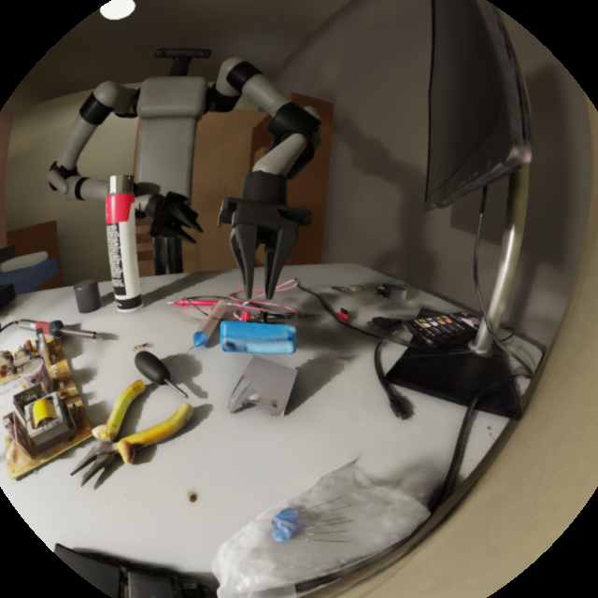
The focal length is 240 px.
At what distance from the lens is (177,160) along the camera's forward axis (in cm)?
53.4

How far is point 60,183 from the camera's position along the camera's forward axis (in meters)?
0.368

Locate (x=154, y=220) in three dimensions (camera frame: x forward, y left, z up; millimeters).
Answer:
(419, 295, 161)

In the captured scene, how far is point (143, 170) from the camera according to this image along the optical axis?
0.501 m

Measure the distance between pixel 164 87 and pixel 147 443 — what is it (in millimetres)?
768

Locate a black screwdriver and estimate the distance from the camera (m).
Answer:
[148,363], 0.211 m

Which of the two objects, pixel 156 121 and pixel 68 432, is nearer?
pixel 68 432

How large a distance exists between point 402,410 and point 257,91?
0.721 metres

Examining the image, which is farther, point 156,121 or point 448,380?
point 156,121

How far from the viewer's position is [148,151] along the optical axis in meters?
0.486

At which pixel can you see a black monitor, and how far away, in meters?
[480, 118], 0.088 meters

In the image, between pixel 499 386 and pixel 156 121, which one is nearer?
pixel 499 386

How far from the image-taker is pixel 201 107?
48.3 cm

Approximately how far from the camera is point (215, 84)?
48.5cm

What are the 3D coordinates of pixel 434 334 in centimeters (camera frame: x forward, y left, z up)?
(32.3, -20.4, -5.2)

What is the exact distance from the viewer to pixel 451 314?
1.255 feet

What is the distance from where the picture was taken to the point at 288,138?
0.835ft

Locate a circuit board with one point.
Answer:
(54, 395)

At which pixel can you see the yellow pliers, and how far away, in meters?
(125, 448), 0.126 meters

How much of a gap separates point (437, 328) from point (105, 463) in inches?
17.18

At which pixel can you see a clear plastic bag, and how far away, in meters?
[277, 538], 0.073 meters

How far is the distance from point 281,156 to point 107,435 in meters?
0.332

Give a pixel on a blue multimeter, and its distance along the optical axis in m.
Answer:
(238, 337), 0.197 m
